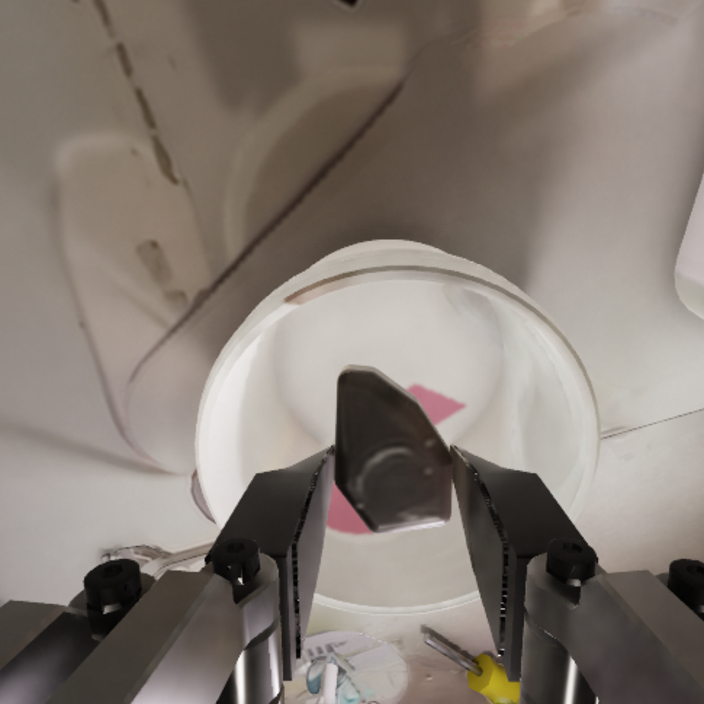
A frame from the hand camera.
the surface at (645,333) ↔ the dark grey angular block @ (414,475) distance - 11.8 cm
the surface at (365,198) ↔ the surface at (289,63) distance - 4.5 cm
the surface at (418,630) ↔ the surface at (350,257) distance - 19.6 cm
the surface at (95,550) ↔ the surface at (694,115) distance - 28.1 cm
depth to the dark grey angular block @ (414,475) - 11.6 cm
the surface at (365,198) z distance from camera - 16.4 cm
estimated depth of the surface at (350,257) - 11.4 cm
